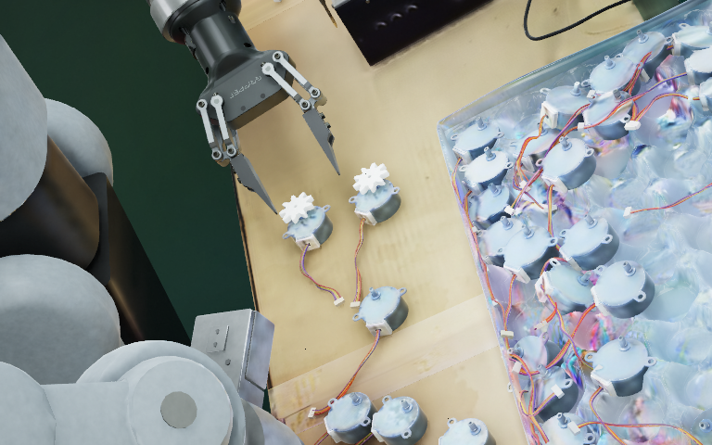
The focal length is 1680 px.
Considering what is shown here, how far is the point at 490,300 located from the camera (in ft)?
3.925

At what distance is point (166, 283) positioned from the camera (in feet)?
9.340

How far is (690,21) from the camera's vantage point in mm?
1329

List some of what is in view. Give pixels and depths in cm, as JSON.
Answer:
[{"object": "round wired module", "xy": [393, 308], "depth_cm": 134.7}, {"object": "motor", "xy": [620, 78], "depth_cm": 129.6}]

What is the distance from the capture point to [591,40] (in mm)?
1490

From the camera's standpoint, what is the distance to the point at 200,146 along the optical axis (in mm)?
3081

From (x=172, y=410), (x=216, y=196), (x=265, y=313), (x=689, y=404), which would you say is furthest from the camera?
(x=216, y=196)

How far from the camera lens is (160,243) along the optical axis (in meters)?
2.934

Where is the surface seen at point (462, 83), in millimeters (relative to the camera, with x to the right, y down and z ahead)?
(97, -127, 1537)

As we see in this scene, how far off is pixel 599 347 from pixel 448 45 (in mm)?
510

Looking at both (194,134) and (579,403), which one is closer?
(579,403)

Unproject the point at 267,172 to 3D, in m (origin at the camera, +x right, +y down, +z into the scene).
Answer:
(-0.083, -0.047, 1.587)

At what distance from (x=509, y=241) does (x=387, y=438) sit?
0.175 m

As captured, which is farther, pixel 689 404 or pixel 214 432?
pixel 689 404

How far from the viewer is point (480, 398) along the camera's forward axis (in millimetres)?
1260

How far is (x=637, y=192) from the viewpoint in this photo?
1238 millimetres

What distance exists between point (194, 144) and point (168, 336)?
1.638 meters

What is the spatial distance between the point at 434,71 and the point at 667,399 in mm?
563
